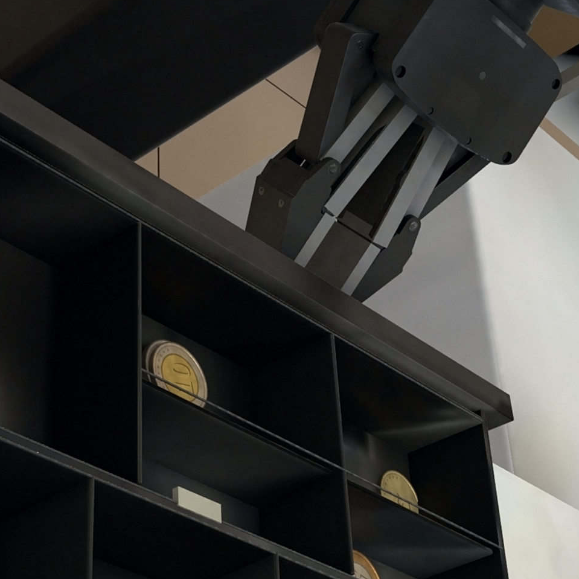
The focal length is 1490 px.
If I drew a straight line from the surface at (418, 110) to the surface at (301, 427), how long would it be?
It comes to 5.0 in.
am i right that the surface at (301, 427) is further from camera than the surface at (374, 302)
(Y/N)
N
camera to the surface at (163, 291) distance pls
Depth: 19.9 in.
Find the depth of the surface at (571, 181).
Close to 63.5 in.
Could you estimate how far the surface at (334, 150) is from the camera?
It's about 21.9 in away.
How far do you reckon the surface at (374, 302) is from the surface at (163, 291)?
Around 36.5 in, point to point.
